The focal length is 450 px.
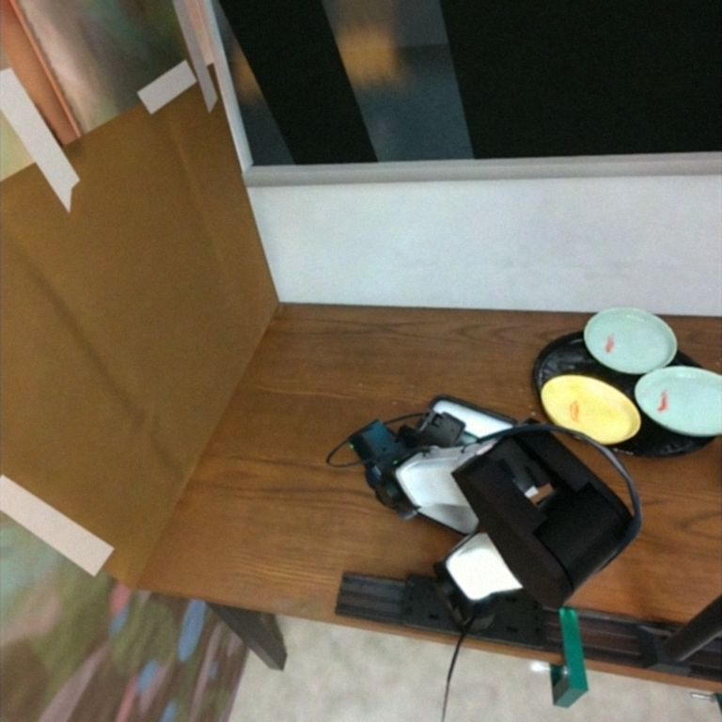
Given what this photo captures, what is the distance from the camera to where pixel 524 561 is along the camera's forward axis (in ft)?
1.157

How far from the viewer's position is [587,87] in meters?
0.858

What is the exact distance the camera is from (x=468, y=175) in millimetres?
971

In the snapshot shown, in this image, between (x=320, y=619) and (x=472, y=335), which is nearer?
(x=320, y=619)

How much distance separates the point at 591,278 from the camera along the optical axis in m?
1.090

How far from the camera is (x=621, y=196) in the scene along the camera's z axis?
0.947 m

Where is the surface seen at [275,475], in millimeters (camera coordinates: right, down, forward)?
(-170, 228, 896)

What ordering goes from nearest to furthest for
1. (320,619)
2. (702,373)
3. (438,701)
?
(320,619) → (702,373) → (438,701)

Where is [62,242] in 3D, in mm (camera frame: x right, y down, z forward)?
(-393, -157, 591)

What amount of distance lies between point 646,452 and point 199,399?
0.886 m

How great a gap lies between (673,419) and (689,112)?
59.1 cm

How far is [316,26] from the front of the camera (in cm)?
86.9

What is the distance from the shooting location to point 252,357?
3.801 feet

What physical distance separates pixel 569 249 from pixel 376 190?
47.1 cm

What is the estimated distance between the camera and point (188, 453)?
2.967 ft

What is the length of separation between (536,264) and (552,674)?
0.832m

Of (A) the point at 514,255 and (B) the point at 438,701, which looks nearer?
(A) the point at 514,255
